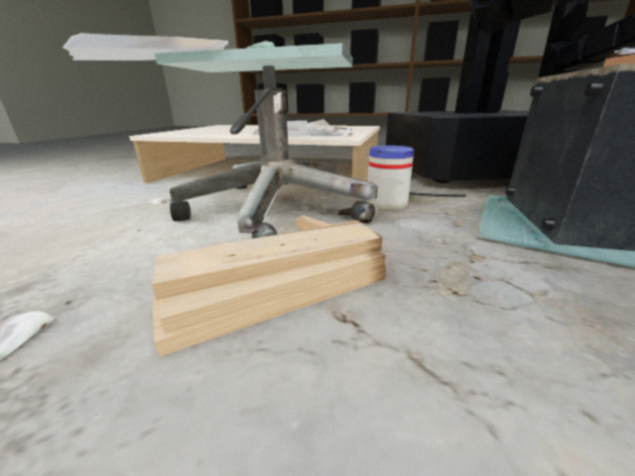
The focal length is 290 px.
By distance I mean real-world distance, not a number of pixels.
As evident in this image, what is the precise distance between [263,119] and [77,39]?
378 mm

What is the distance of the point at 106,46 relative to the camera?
0.569 m

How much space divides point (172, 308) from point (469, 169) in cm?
102.1

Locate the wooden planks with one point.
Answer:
(307, 278)

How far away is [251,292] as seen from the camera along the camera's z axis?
0.418 metres

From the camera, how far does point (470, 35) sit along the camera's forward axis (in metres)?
1.134

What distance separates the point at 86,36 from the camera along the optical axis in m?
0.559

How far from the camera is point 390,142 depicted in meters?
1.426

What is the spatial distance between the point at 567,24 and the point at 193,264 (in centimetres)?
145.8

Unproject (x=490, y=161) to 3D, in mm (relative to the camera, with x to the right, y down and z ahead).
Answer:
(601, -267, 1020)

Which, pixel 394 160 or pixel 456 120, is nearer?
pixel 394 160

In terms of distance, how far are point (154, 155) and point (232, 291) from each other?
108.1cm

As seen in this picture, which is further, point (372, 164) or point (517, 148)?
point (517, 148)

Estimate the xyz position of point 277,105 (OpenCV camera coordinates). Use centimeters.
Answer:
(-10.1, -33.1, 73.5)

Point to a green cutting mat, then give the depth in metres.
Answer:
(508, 222), 0.737 metres

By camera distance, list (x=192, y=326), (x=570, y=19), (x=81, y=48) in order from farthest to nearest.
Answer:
(x=570, y=19) → (x=81, y=48) → (x=192, y=326)

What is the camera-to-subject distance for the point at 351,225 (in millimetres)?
569

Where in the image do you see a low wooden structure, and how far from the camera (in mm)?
[163, 146], 1278 mm

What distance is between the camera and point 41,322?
0.425 m

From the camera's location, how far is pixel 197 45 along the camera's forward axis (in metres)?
0.603
